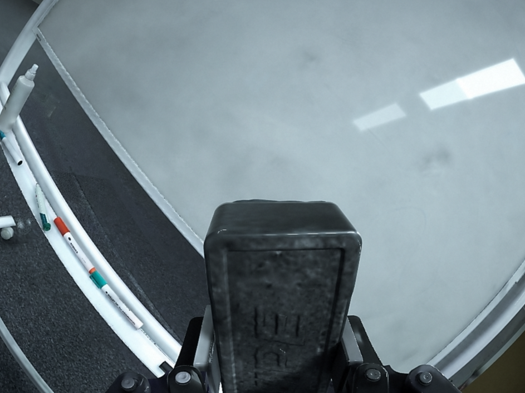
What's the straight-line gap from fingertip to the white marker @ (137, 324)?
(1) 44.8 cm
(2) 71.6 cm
(1) 44.8 cm

